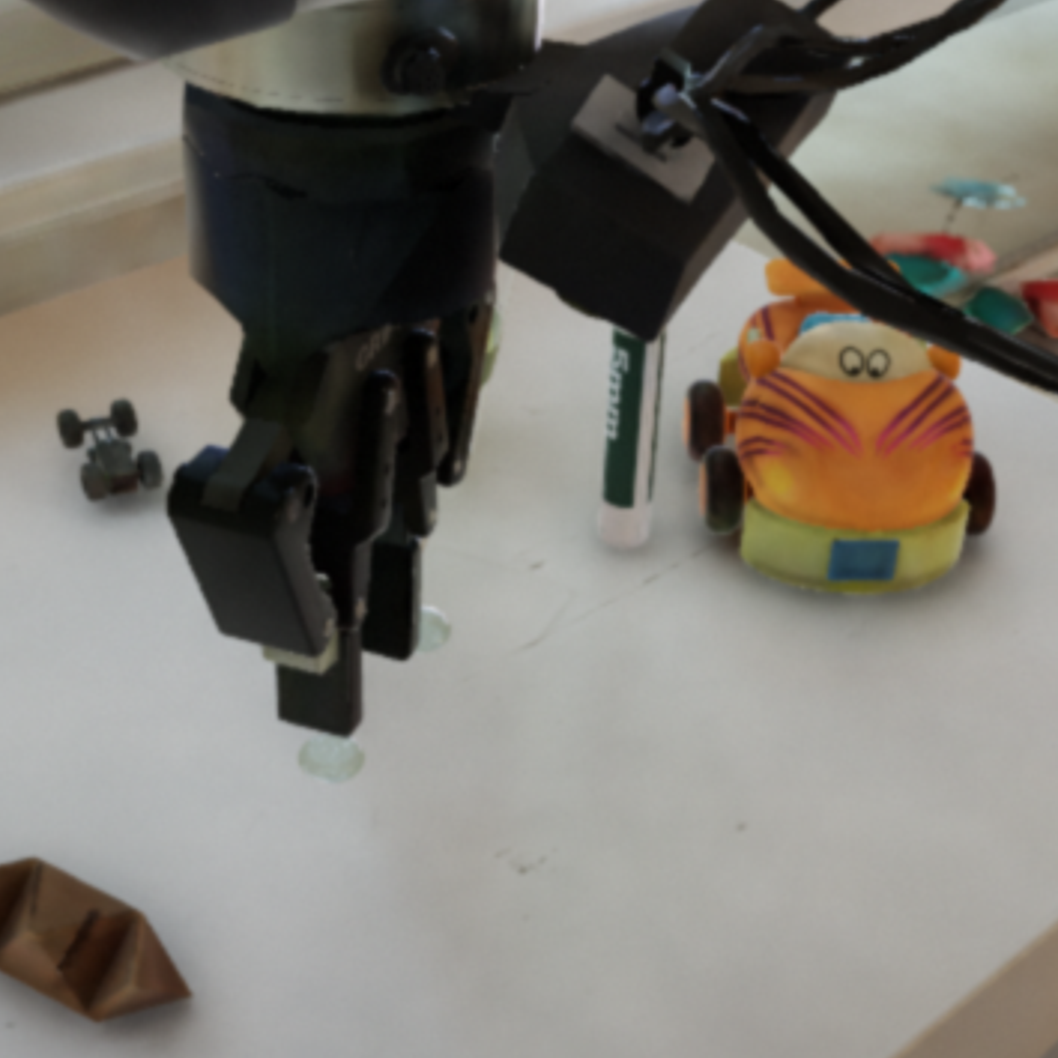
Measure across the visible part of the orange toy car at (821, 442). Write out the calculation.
Physical size ~ 11.1 cm
Endpoints: (706, 379), (983, 532)
Apparent size = sqrt((983 - 706)**2 + (532 - 379)**2) = 316 px
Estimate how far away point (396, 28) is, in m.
0.429
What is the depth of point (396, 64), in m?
0.429
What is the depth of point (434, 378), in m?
0.531
